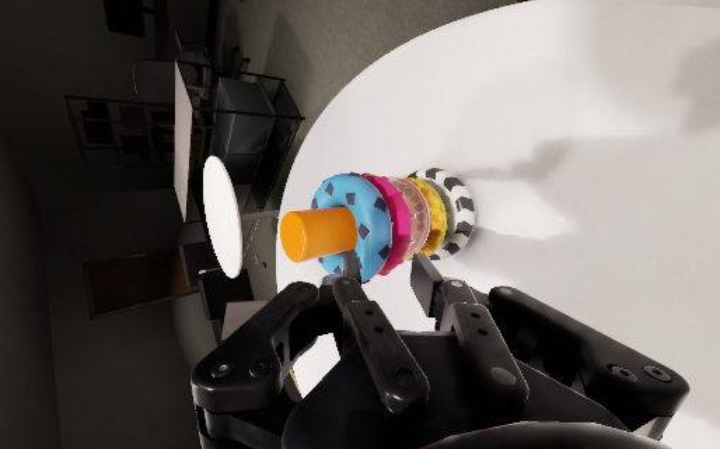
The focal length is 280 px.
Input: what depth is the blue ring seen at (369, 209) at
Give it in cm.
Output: I'd estimate 21.0 centimetres.
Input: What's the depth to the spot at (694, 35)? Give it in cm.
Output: Around 19.3 centimetres.
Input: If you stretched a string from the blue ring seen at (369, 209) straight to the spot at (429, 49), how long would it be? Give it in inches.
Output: 8.6 inches or so.
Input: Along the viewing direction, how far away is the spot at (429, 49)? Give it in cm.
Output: 32.1 centimetres or so.
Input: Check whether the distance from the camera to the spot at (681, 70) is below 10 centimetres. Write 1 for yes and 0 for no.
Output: 0
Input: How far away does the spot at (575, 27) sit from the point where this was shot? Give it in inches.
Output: Close to 9.1 inches.
